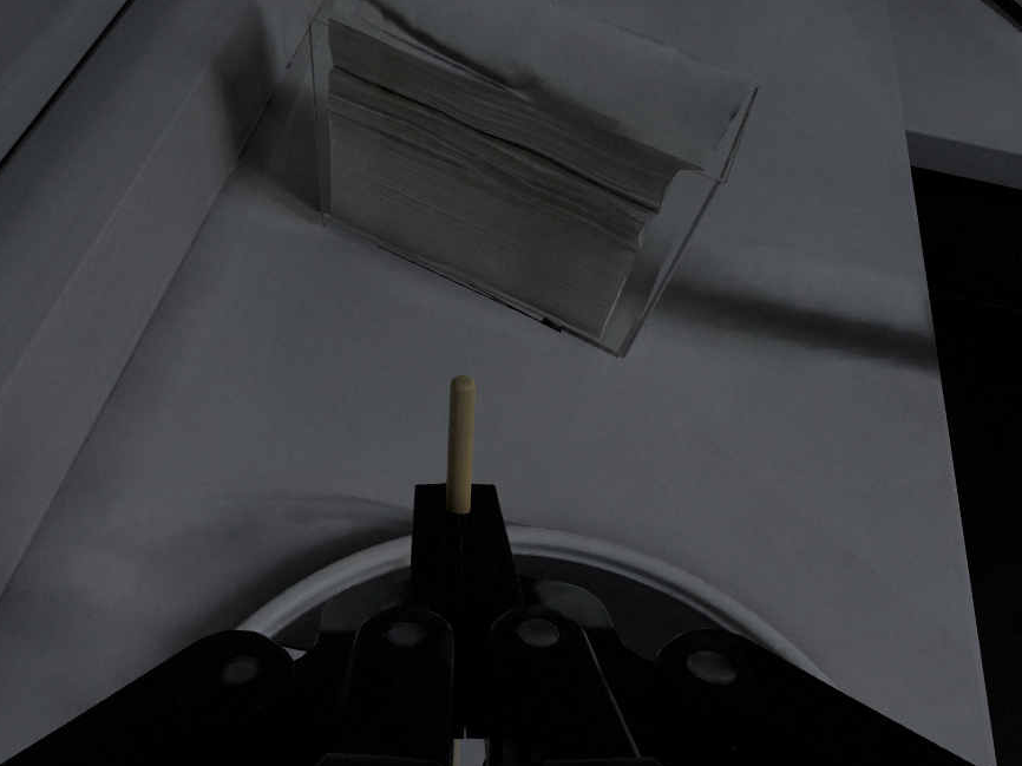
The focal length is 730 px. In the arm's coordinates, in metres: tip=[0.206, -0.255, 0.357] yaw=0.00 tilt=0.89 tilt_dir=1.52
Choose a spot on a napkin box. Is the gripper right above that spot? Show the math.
Napkin box: pixel (654, 194)
Going straight down, the gripper lands at: (394, 721)
Error right in the image ≈ 0.142 m
Error up in the image ≈ 0.268 m
Image right, in the arm's axes = (cos(yaw), sin(yaw)) = (cos(0.00), sin(0.00)) = (1.000, 0.000)
Image up, in the arm's axes = (-sin(yaw), cos(yaw)) = (0.000, 1.000)
Move = error right × image right + error up × image up = 0.142 × (1.000, 0.000) + 0.268 × (0.000, 1.000) = (0.142, 0.268) m
Target = tip + move = (0.206, -0.255) + (0.142, 0.268) = (0.348, 0.013) m
Length of the move = √(0.142² + 0.268²) = 0.303 m
Lined up (within 0.02 m)? 0.303 ≥ 0.02, so no
